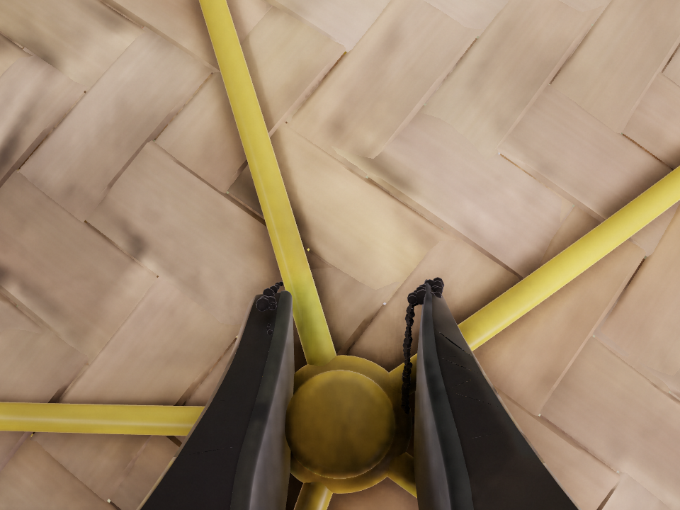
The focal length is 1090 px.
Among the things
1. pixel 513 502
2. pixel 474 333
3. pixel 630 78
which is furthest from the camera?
pixel 630 78

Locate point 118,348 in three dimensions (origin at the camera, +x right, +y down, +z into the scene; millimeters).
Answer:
(-31, 13, 154)

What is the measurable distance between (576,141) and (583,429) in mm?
43

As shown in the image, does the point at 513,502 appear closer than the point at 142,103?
Yes

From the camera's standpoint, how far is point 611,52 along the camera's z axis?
0.171 m

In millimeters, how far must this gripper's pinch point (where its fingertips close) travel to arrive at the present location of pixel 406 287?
13

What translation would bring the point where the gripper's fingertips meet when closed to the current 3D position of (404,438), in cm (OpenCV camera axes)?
(0.7, 1.3, 0.0)

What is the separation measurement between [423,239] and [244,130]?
1.20 inches

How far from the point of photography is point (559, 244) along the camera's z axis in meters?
0.158

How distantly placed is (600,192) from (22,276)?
86mm

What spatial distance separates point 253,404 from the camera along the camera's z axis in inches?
4.68

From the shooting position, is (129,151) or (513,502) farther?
(129,151)

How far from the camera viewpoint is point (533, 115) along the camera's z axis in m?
0.165

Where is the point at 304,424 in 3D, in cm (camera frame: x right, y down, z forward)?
(-0.4, 2.1, 13.3)

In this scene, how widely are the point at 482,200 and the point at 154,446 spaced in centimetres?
5.8

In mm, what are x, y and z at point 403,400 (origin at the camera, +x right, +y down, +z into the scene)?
(8, 19, 144)

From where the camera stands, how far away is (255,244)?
0.510ft

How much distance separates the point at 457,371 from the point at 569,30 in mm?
74

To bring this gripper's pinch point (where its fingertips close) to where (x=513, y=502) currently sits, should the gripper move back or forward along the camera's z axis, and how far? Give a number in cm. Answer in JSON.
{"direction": "back", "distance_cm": 4.0}

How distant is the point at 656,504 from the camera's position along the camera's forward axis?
0.499 ft

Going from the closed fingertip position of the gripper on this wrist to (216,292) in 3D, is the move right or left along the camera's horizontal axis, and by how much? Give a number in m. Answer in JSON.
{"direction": "left", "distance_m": 0.019}

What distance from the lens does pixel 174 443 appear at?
0.490 feet

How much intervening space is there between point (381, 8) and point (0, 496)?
9.2 centimetres

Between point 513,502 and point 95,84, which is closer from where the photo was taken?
point 513,502

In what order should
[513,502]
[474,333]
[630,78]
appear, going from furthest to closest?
[630,78]
[474,333]
[513,502]

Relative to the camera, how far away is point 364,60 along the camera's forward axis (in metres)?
0.166

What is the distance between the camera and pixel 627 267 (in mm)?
158
